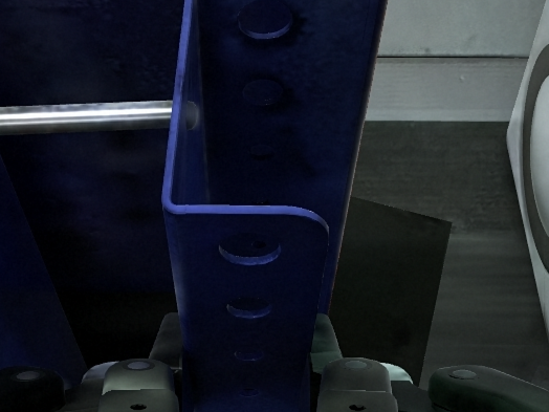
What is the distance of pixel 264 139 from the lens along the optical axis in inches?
7.72

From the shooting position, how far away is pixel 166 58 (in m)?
0.217

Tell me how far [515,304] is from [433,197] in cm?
22.1

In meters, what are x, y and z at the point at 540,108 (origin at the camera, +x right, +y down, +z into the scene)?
(0.371, -0.136, 1.254)

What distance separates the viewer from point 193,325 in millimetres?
163

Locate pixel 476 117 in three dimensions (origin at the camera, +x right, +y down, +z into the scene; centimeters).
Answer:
(35.5, -15.5, 157.7)

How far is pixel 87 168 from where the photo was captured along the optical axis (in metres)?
0.258

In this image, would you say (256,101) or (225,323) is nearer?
(225,323)

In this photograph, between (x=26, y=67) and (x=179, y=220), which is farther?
(x=26, y=67)

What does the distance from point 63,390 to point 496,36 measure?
1526 millimetres

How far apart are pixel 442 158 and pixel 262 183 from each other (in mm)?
1357

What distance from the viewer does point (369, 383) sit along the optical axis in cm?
15.1

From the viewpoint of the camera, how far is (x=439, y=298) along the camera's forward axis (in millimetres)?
1402

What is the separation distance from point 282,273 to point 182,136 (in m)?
0.027

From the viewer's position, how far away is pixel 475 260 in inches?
56.59

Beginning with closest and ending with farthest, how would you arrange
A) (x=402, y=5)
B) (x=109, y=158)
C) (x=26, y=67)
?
(x=26, y=67)
(x=109, y=158)
(x=402, y=5)

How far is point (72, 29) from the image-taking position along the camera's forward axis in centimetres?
20.8

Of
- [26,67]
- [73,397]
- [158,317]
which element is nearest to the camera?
[73,397]

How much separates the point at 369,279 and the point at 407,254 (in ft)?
0.061

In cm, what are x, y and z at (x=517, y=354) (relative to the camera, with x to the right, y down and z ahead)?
(36.4, 22.3, 135.9)

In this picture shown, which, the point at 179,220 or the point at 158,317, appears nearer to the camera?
the point at 179,220

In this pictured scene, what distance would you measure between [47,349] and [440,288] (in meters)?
1.210

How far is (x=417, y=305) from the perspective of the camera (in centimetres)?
33.3
